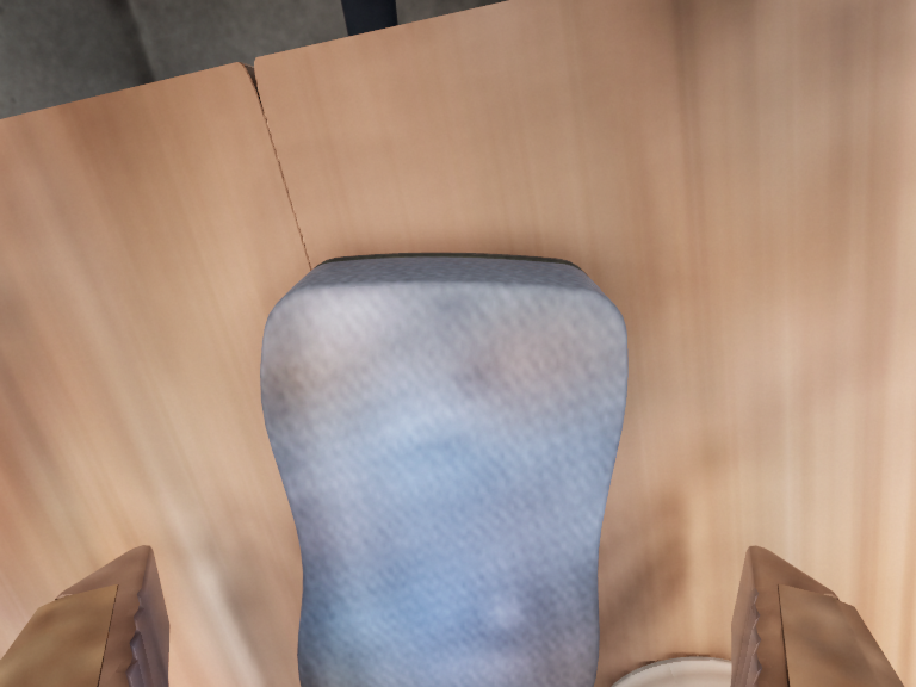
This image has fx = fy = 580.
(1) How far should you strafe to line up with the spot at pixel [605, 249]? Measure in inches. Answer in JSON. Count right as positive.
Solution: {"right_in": 1.5}
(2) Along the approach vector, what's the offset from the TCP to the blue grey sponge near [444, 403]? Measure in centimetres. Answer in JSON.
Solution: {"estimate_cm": 0.7}
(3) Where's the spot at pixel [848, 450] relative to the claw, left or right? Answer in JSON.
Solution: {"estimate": "right"}
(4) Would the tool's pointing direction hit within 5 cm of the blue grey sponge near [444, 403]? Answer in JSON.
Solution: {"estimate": true}
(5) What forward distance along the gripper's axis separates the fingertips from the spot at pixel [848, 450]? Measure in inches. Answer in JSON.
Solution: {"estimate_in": 1.5}
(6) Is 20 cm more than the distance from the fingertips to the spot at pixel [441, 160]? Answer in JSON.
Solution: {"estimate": true}
